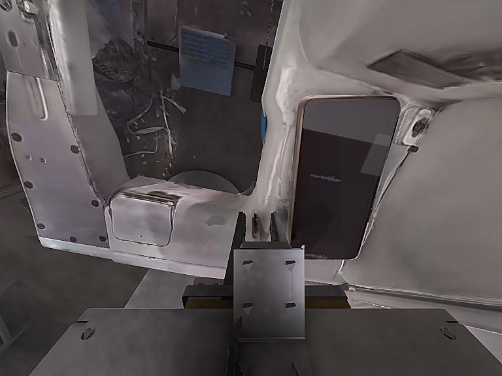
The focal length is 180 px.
Lining my fingers up with the surface at (29, 32) takes a sideways move of 17.1 centimeters to the left.
Lining my fingers up with the surface at (133, 241) takes a sideways move of 14.7 centimeters to the left.
Lining my fingers up with the surface at (308, 71) takes a sideways move of 3.9 centimeters to the right.
To be aimed dead at the surface at (308, 71), I should move in my camera view up.
Aiming the end effector at the surface at (133, 241) requires, in the camera image, a move down.
